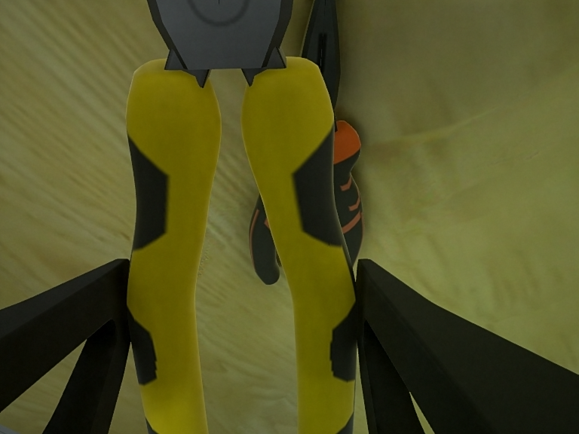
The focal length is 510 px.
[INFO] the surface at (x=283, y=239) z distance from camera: 9.9 centimetres
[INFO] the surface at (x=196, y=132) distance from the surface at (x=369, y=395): 6.1 centimetres
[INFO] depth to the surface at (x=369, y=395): 10.1 centimetres
